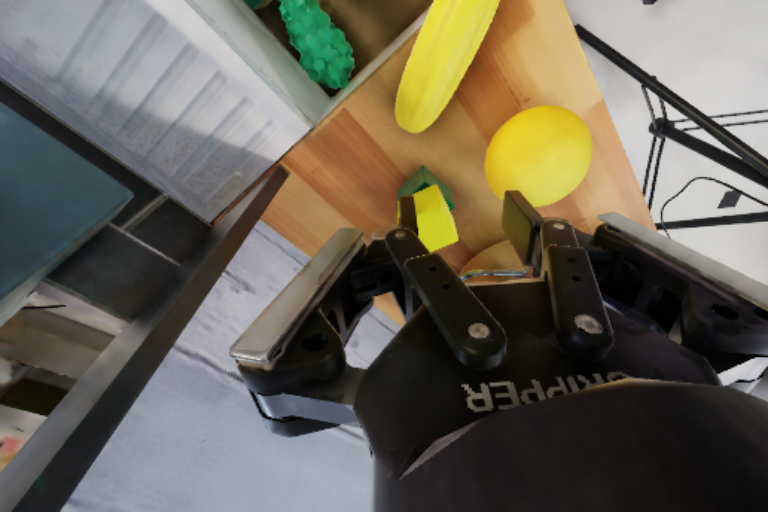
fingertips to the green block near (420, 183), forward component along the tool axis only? Looks like 52 mm.
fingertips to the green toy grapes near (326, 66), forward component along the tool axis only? Looks like 138 mm.
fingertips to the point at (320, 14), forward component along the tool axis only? Looks like 138 mm.
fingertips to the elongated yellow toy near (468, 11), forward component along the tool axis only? Looks like 40 mm.
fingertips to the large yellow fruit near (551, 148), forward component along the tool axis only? Looks like 22 mm.
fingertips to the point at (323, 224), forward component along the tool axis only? Looks like 84 mm.
